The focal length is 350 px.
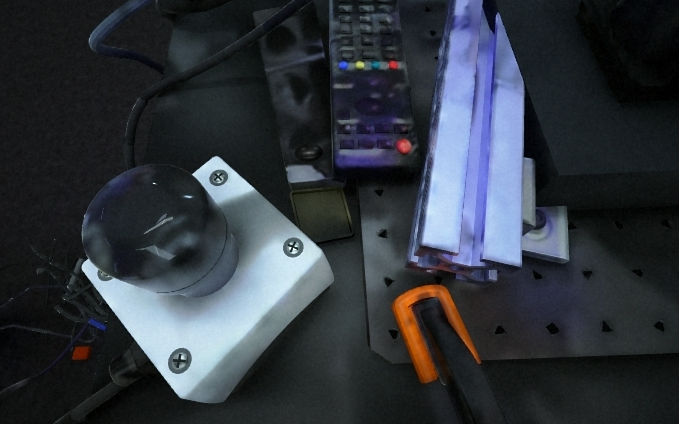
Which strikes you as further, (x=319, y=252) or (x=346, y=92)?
(x=346, y=92)

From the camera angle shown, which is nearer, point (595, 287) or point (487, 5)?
point (595, 287)

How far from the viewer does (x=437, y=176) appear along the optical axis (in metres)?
0.156

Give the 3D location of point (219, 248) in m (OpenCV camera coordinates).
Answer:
(-0.039, 0.011, 0.112)

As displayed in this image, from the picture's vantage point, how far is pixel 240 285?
0.137 meters

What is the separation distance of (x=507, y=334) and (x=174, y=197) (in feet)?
0.526

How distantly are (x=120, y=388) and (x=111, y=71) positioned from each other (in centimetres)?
138.6

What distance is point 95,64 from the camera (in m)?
1.209

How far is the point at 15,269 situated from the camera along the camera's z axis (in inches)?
36.34

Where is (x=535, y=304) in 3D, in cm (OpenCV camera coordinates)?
(9.6, 4.5, 17.8)

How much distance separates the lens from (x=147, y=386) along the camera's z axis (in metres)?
0.174

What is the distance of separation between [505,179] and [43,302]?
1144 millimetres

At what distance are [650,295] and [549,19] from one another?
0.154 metres

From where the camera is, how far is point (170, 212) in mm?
94

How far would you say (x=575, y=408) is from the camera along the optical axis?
0.565 feet

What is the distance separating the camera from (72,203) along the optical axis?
0.998 meters

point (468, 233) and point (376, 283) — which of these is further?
point (376, 283)
